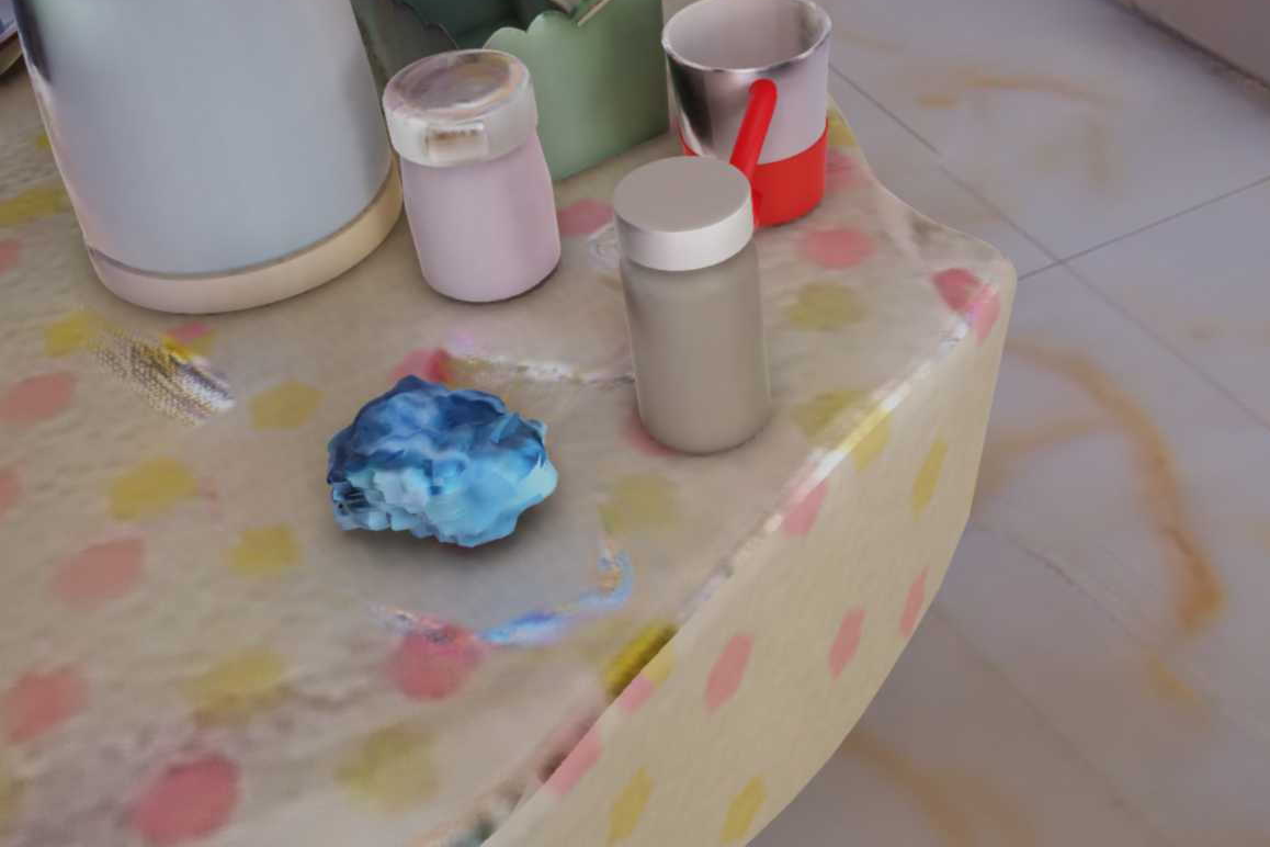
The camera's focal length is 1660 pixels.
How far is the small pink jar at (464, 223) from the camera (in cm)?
71.0
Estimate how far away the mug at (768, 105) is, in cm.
73.5
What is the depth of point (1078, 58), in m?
2.372
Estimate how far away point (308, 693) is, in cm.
55.8
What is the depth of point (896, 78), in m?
2.373
